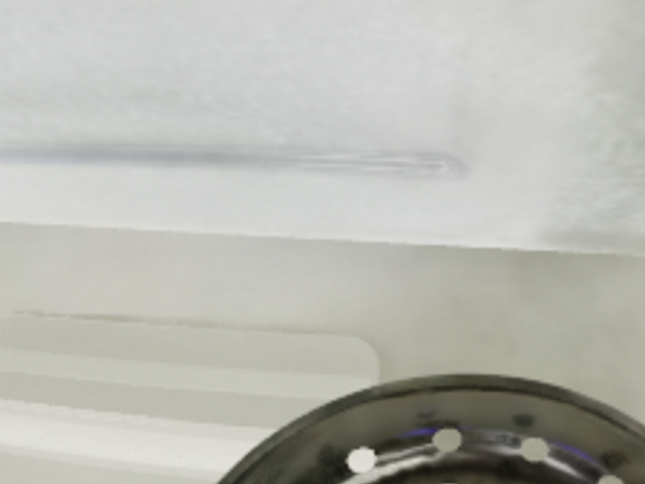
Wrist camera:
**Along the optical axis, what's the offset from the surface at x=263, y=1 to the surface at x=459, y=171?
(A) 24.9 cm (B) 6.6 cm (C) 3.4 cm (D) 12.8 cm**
(C)

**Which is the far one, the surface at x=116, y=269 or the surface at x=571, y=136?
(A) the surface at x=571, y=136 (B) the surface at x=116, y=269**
(B)

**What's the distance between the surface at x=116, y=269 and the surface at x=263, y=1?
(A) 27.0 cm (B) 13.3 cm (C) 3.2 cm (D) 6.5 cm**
(B)

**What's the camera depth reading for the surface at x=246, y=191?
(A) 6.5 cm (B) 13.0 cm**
(B)

